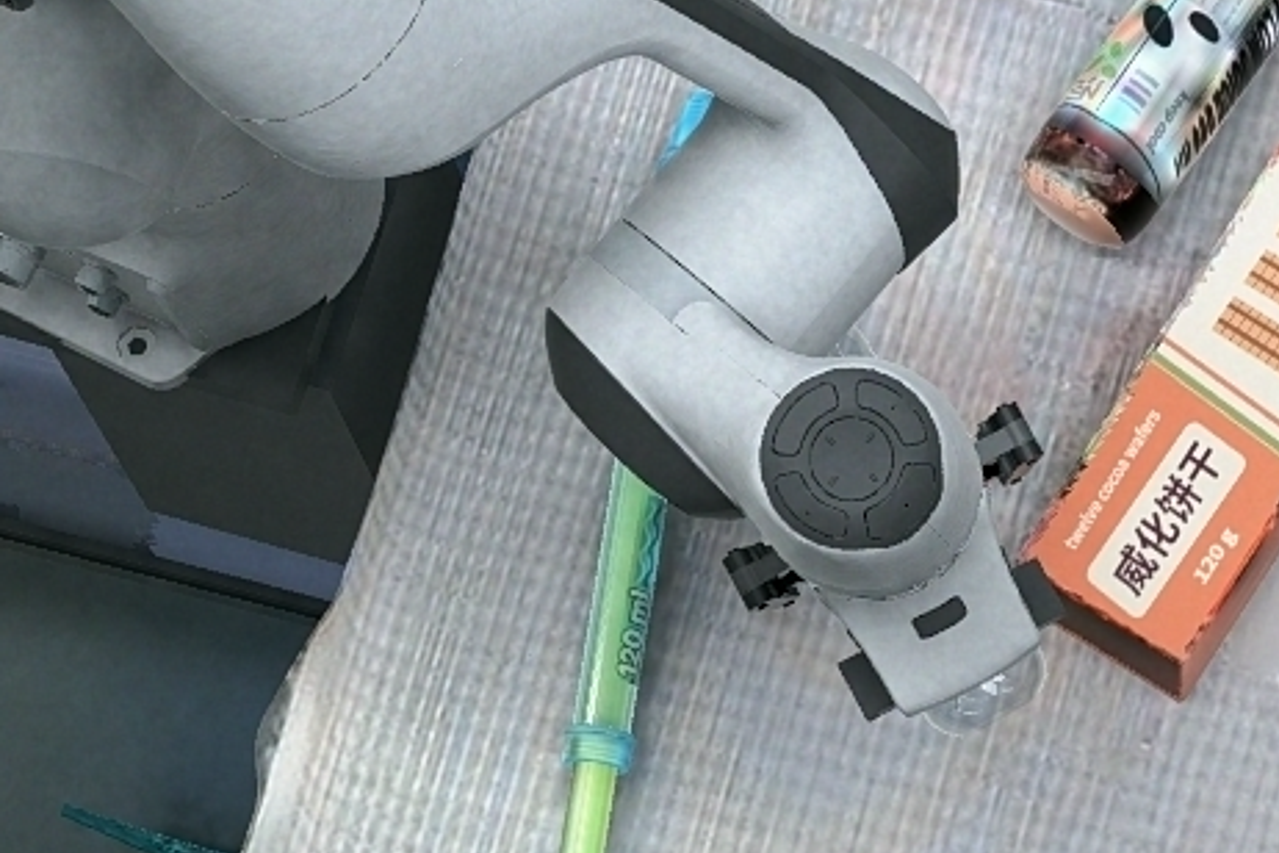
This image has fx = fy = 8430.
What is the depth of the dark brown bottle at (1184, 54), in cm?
359.6
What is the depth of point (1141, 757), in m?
3.586
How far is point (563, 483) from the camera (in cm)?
363.5
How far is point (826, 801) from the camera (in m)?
3.588
